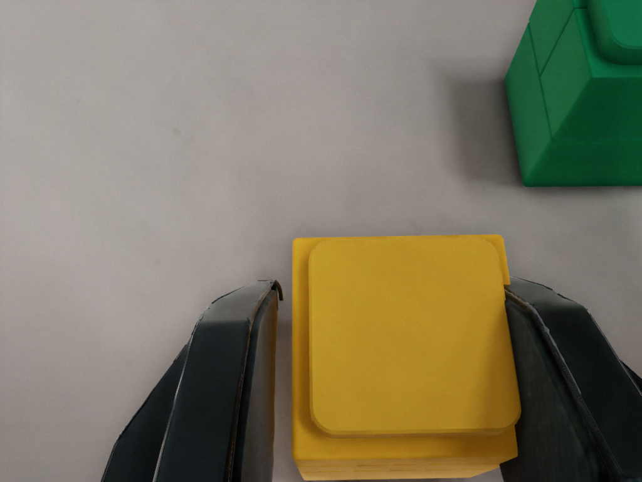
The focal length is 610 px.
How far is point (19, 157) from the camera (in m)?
0.143
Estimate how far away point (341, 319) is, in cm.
8.2
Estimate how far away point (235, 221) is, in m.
0.137
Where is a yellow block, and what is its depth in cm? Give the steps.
Position in the image: (401, 366)
Opposite edges: (292, 359), (513, 355)
Apparent size = √((513 − 292)² + (359 − 355)²) = 221 px
Real size ≈ 2.9 cm
Depth = focal length × real size ÷ apparent size = 610 × 2.9 ÷ 221 = 8.0 cm
